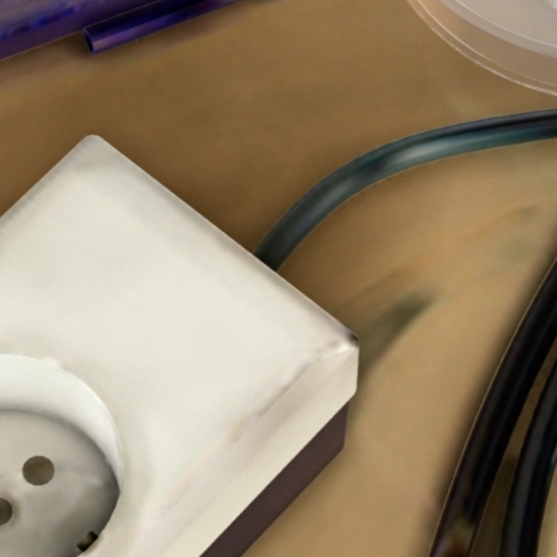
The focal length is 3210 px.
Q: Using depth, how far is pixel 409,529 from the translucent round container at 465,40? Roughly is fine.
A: 9 centimeters
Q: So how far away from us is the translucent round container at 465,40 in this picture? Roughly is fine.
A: 56 centimeters
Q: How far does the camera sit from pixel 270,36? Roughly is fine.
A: 58 centimeters
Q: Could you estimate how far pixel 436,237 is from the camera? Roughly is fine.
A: 56 centimeters
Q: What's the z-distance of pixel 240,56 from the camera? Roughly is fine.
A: 58 centimeters
